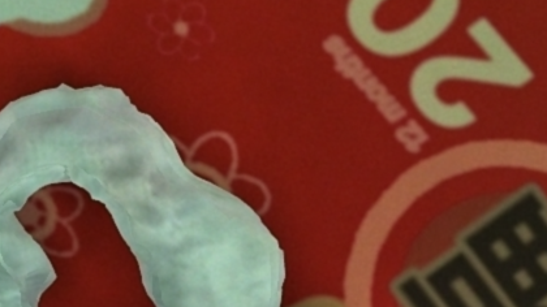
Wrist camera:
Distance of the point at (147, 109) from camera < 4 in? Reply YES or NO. NO
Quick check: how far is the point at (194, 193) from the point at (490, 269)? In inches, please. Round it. around 2 in
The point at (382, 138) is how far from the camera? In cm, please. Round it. around 18 cm
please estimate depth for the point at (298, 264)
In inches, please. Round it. around 7 in
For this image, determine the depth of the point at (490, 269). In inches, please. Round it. around 7 in
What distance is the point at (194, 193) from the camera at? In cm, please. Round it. around 15 cm
